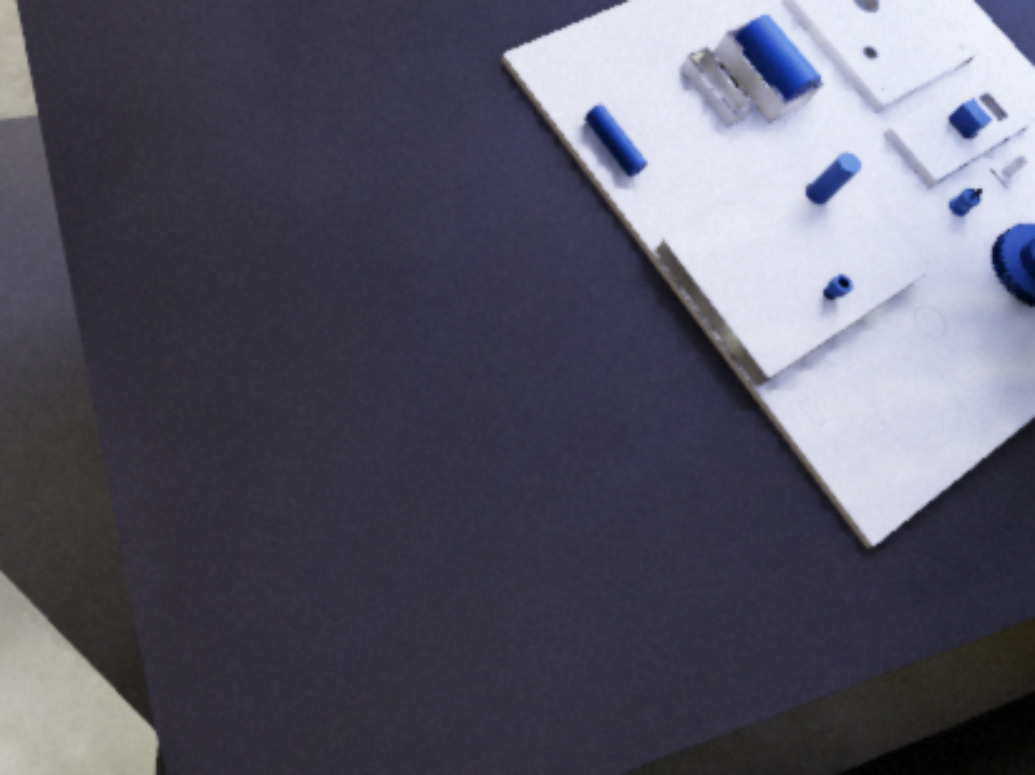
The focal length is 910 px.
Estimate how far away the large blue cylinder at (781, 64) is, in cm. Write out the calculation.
Physical size ≈ 5.9 cm
Edge pixels: (748, 25), (803, 90)
Size in pixels = √((803 - 748)² + (90 - 25)²) = 85 px
Distance = focal length · physical size / size in pixels = 910 · 5.9 / 85 = 63.2 cm
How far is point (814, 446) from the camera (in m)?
0.541
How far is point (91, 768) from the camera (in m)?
0.583
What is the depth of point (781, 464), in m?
0.540
